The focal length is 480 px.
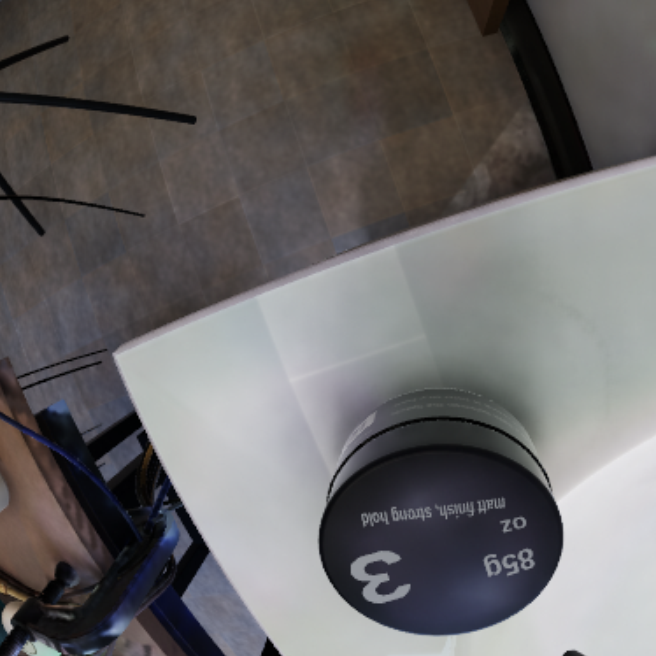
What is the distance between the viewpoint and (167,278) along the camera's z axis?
1133mm

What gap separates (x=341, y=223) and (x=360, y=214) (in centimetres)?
4.6

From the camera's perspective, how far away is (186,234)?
1101mm

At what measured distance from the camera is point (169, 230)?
1108 mm

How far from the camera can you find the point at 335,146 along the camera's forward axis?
0.995 meters

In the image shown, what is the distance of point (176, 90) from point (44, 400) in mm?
958

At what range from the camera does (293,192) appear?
103.2 cm

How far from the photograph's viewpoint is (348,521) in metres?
0.125

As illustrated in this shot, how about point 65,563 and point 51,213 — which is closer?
point 65,563

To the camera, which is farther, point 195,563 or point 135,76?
point 135,76

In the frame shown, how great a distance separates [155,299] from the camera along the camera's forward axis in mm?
1150

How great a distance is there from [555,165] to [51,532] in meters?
1.043

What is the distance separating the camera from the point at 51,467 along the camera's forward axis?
0.283 m

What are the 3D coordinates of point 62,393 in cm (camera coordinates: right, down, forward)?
(-79.7, 18.5, 127.7)

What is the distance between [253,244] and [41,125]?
2.532 feet

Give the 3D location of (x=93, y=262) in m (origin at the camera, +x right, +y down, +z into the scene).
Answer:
(-0.625, -0.172, 1.169)

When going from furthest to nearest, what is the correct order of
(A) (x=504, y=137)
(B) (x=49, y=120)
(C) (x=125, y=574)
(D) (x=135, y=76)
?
(B) (x=49, y=120)
(D) (x=135, y=76)
(A) (x=504, y=137)
(C) (x=125, y=574)

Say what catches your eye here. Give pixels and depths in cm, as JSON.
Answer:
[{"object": "black round jar", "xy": [462, 406], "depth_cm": 14.0}]
